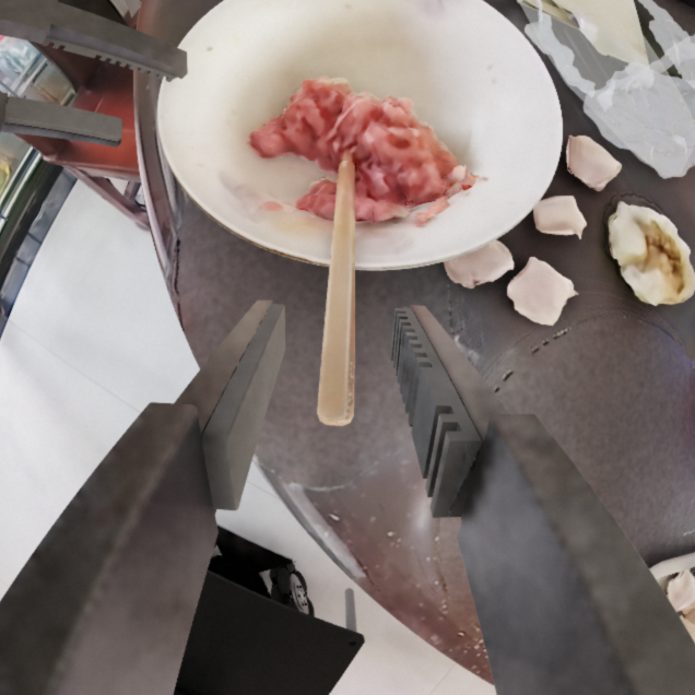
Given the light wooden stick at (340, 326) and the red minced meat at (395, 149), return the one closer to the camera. The light wooden stick
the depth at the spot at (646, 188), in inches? Approximately 8in
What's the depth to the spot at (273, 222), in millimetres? Approximately 154mm
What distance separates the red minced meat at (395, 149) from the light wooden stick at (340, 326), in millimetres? Approximately 98mm
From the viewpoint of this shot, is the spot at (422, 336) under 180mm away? Yes
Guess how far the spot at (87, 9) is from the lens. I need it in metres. Approximately 0.44m
